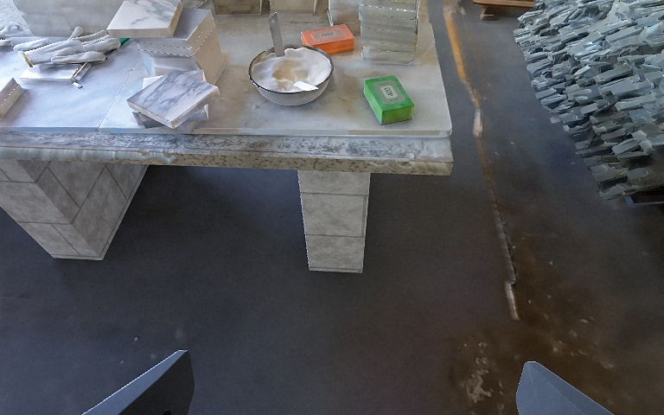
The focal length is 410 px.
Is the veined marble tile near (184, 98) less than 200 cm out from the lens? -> Yes.
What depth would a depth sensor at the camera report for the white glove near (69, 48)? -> Its depth is about 82.6 cm.
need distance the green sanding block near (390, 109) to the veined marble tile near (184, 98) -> Best guess: 32.8 cm.
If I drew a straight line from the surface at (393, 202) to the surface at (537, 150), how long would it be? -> It comes to 73.0 cm.
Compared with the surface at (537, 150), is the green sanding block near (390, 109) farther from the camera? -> No.
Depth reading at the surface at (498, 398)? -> Looks like 118.3 cm.
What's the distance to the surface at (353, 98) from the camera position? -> 74.3 cm from the camera.
